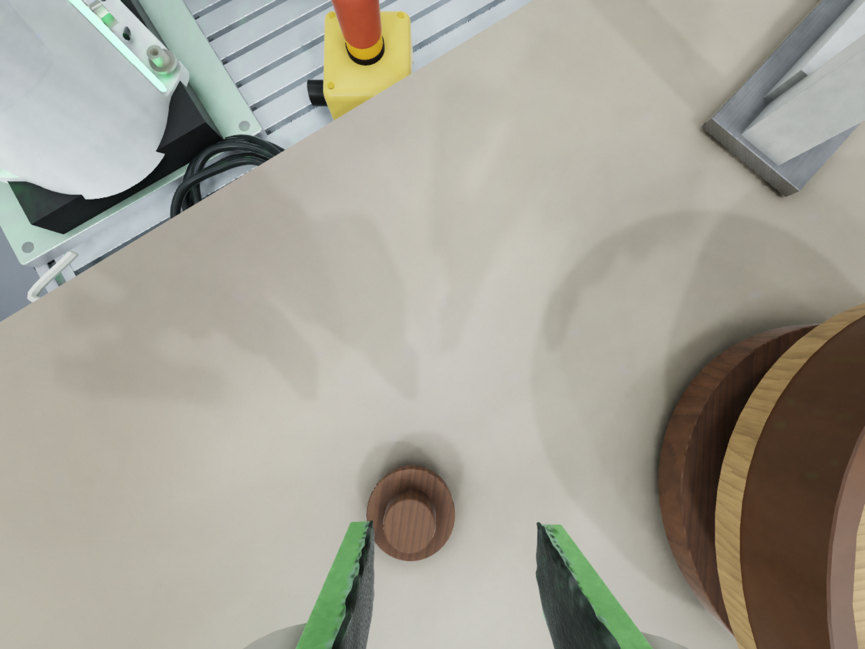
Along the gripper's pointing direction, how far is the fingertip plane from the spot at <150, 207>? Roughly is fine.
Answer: 18 cm
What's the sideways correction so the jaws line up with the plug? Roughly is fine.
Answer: left: 2 cm
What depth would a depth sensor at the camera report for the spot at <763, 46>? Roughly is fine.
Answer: 15 cm
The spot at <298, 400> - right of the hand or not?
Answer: no
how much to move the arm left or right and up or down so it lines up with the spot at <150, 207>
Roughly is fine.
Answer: left: 28 cm, then up: 20 cm
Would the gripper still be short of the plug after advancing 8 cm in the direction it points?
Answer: no
